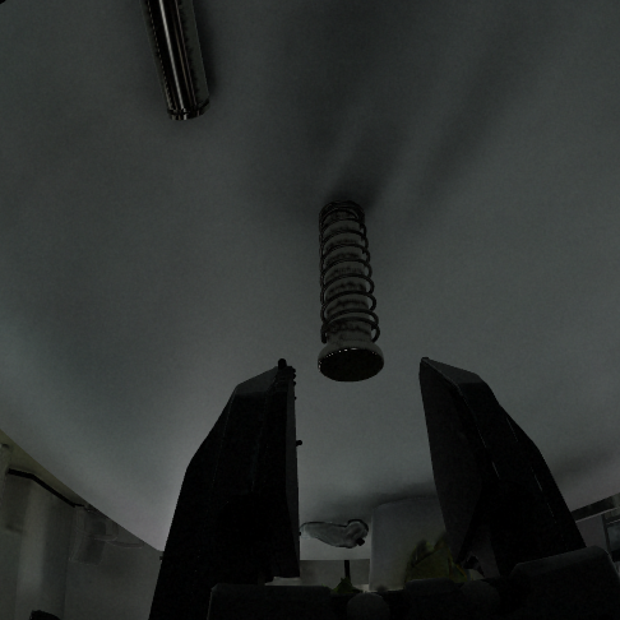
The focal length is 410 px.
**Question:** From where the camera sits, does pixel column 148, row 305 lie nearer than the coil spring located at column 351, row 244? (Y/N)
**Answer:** N

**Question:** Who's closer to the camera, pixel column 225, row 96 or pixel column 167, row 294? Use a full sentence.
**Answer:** Weighing pixel column 225, row 96 against pixel column 167, row 294 for camera distance, the nearer is pixel column 225, row 96.

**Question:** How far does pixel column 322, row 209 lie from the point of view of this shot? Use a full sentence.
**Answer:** The camera sees pixel column 322, row 209 at a depth of 0.134 m.

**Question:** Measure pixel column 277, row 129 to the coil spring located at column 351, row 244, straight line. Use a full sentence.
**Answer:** Going straight from pixel column 277, row 129 to the coil spring located at column 351, row 244 covers 0.041 m.

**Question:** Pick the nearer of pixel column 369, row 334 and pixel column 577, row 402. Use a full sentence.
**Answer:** Of pixel column 369, row 334 and pixel column 577, row 402, the lower depth value goes to pixel column 369, row 334.

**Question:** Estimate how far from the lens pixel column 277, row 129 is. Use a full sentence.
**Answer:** From the lens, pixel column 277, row 129 is about 0.112 m away.

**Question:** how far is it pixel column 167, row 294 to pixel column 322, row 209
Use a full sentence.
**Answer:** The actual distance between pixel column 167, row 294 and pixel column 322, row 209 is close to 0.079 m.

